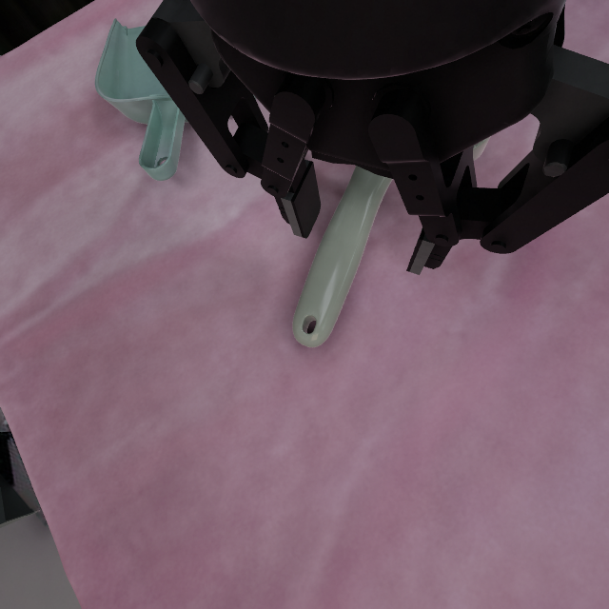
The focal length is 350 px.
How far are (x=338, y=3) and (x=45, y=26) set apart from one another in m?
0.900

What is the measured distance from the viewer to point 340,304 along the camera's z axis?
0.674ft

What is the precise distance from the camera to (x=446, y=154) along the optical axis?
0.315ft

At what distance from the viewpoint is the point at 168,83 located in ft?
0.370

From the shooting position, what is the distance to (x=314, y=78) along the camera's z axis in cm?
8.8

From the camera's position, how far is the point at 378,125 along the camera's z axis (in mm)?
84

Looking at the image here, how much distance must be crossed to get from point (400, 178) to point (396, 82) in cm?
2.7

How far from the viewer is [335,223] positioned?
0.660 feet

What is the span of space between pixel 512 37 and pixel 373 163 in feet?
0.156

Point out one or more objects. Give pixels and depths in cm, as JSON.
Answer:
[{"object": "lint roller", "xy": [326, 308], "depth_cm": 20.3}]

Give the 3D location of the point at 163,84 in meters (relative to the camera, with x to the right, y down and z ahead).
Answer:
(-0.046, -0.072, 0.114)

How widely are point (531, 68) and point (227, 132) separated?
0.319 ft

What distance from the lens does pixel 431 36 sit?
50 millimetres

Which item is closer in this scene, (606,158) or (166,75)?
(606,158)

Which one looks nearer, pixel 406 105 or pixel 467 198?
pixel 406 105

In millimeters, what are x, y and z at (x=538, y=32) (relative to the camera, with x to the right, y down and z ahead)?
(43, -50, 64)

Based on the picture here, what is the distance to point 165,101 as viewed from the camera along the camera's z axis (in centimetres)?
25.7
